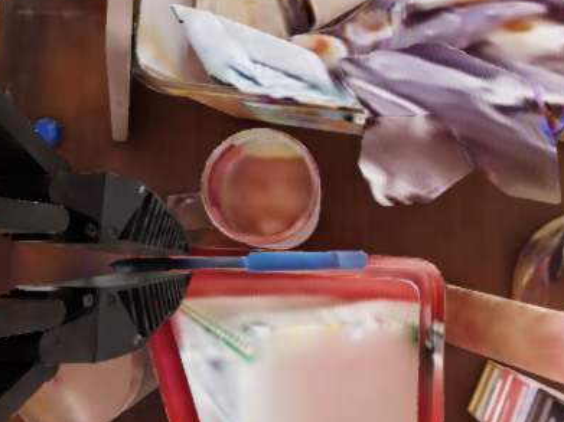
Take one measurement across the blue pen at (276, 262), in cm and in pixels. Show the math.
Actual size ≈ 11.3 cm
Edge pixels: (112, 262), (367, 262)
Size in pixels = 367 − 112 = 255 px
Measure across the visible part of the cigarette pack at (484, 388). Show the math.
Actual size ≈ 4.3 cm
Edge pixels: (476, 418), (493, 362)
Size in pixels = √((493 − 476)² + (418 − 362)²) = 59 px
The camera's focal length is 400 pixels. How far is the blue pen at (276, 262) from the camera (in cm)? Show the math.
Distance from the camera = focal length × actual size / size in pixels = 400 × 11.3 / 255 = 17.7 cm
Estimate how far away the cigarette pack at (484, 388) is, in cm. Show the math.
Distance from the camera = focal length × actual size / size in pixels = 400 × 4.3 / 59 = 29.2 cm
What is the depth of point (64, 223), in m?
0.106
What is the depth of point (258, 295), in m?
0.221
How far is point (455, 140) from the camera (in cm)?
22.0
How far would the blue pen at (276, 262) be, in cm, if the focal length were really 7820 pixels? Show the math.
Distance from the camera = focal length × actual size / size in pixels = 7820 × 11.3 / 255 = 346.5 cm
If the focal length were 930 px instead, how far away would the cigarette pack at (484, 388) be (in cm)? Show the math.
Distance from the camera = focal length × actual size / size in pixels = 930 × 4.3 / 59 = 67.8 cm
